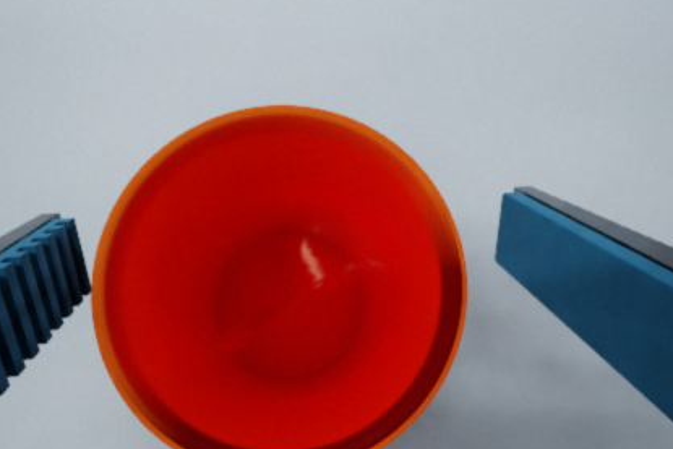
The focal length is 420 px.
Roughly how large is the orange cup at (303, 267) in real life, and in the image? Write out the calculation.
Real size ≈ 6.8 cm
Endpoints: (145, 426), (413, 158)
Apparent size = √((413 - 145)² + (426 - 158)²) = 379 px
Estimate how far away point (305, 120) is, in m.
0.088
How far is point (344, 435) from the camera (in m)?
0.078
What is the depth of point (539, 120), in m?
0.176
